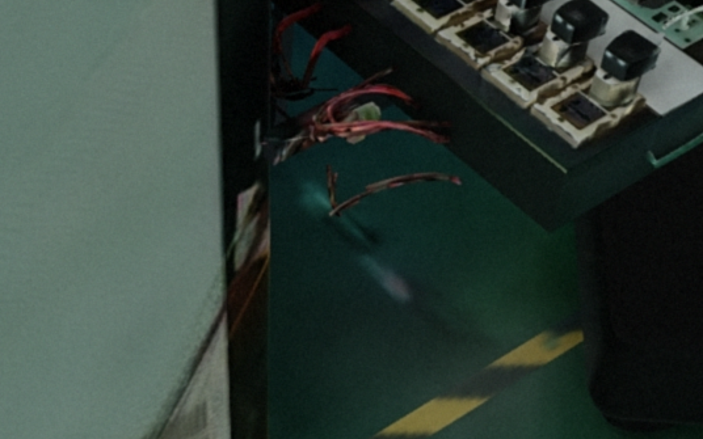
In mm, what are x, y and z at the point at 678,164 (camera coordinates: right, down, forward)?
(479, -81, 2244)

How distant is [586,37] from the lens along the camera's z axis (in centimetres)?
156.5

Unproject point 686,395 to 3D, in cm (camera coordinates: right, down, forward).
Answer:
(45.0, 23.6, 206.7)

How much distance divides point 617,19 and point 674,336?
540 mm

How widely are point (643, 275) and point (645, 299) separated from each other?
0.042m

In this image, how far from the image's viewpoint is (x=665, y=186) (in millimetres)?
2211

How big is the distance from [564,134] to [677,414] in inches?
28.46

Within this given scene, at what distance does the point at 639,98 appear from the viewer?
1.556 metres

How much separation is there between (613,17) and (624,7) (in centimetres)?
3.1

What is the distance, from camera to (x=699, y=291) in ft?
6.804

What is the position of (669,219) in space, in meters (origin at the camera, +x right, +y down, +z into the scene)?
(0.449, 0.000, 2.165)

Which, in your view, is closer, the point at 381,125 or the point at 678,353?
the point at 381,125

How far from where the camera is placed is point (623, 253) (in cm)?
211.5

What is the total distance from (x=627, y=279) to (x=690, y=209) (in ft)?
0.576

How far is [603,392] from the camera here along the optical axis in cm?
209.1

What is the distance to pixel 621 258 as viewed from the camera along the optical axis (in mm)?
2110

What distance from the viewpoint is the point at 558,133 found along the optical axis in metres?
1.519

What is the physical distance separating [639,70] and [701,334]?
0.606 m

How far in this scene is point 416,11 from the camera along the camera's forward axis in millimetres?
1622
